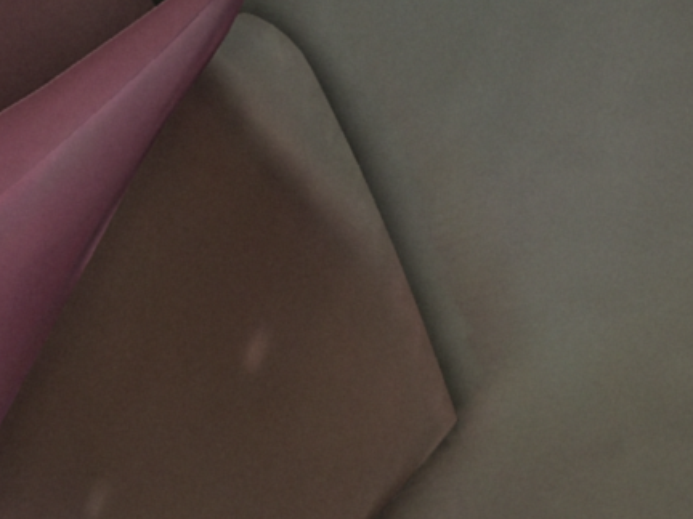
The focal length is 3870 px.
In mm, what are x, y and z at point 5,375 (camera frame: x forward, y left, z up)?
(938, 83, -28)

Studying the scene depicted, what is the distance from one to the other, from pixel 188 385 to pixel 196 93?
7.6cm

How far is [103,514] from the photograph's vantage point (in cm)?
97.5

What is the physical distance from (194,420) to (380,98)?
0.10m

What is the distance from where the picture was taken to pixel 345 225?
100.4cm

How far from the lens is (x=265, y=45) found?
3.304ft

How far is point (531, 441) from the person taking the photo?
3.307 feet

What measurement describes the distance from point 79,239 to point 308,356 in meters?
0.08

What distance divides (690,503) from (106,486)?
155 millimetres

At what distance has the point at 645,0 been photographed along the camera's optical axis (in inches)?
40.72

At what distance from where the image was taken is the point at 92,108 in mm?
942

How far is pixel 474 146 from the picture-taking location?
1019 millimetres

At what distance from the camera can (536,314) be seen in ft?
3.33

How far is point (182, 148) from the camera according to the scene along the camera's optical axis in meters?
1.00

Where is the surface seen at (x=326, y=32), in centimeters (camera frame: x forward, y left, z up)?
(101.8, 0.5, 6.0)

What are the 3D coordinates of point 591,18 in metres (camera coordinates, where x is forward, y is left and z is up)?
(1.031, -0.065, 0.064)
